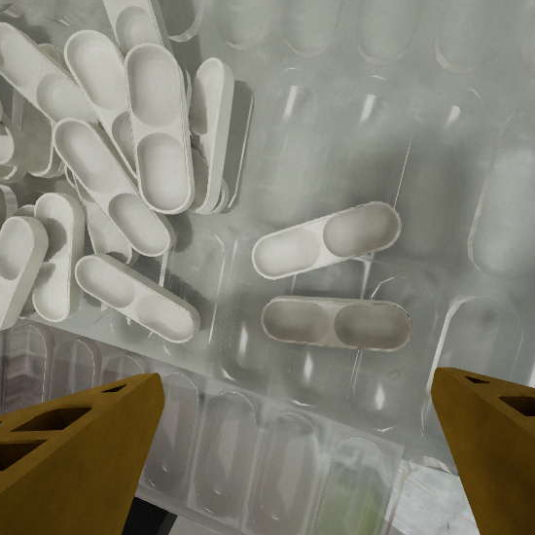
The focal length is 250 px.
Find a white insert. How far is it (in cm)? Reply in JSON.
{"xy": [367, 335], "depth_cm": 10.8}
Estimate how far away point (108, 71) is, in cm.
10.5
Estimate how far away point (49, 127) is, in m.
0.130
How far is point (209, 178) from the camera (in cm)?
10.6
